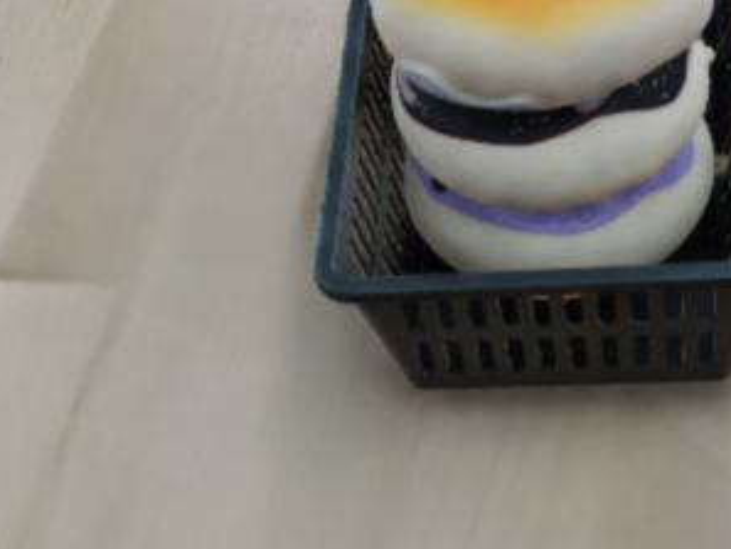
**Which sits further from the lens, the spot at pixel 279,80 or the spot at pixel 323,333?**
The spot at pixel 279,80

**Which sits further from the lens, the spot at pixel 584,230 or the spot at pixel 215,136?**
The spot at pixel 215,136

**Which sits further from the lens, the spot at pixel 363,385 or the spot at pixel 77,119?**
The spot at pixel 77,119

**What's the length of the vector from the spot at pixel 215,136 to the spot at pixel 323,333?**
Around 9.6 cm

